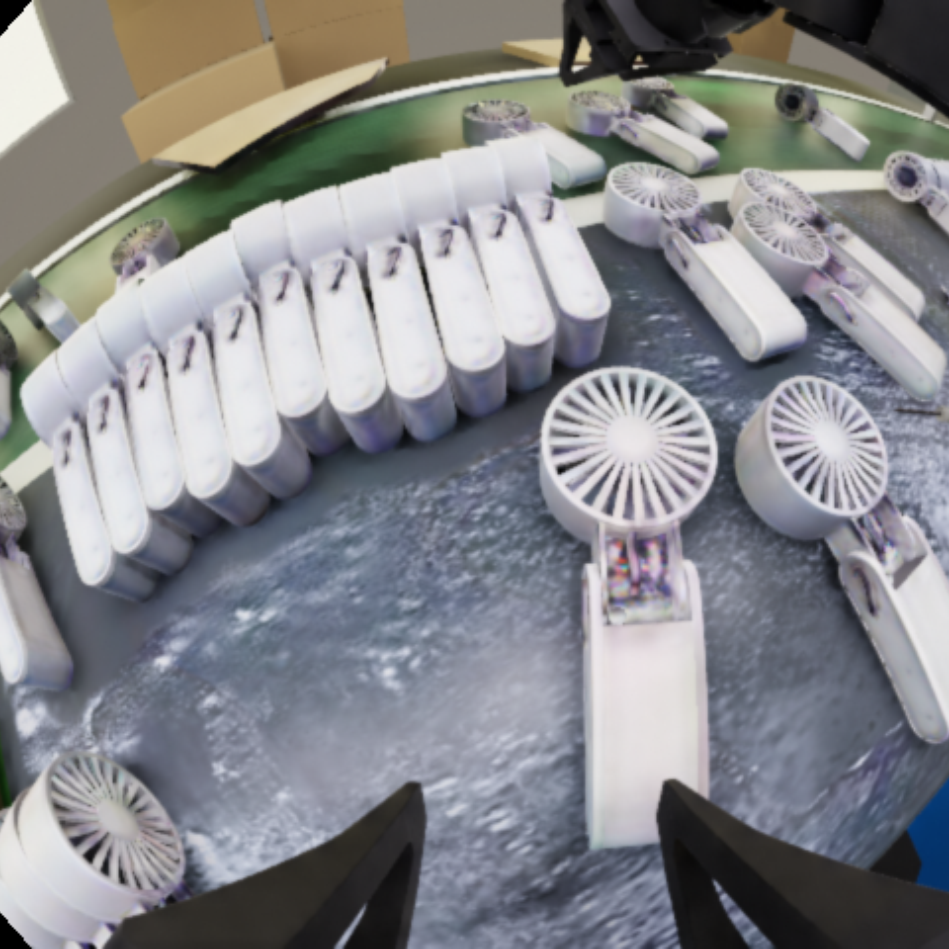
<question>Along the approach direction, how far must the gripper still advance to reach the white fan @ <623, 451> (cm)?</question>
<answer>That'd be 8.3 centimetres.</answer>
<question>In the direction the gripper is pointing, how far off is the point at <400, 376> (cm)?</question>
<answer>Estimated 10.1 centimetres.</answer>
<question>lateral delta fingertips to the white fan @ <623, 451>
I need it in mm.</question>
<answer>My estimate is 31 millimetres to the right.</answer>
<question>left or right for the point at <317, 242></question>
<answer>Left.</answer>
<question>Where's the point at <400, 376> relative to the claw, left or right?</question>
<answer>Left!</answer>
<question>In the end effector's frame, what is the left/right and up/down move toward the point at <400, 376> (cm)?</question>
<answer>Move the gripper 5.4 centimetres to the left and 10.5 centimetres up.</answer>
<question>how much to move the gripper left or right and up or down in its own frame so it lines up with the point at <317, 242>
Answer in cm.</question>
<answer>The alignment correction needed for the point at <317, 242> in the tool frame is 11.5 centimetres to the left and 18.6 centimetres up.</answer>
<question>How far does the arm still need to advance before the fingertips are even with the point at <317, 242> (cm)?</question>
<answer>14.3 centimetres from the fingertips.</answer>
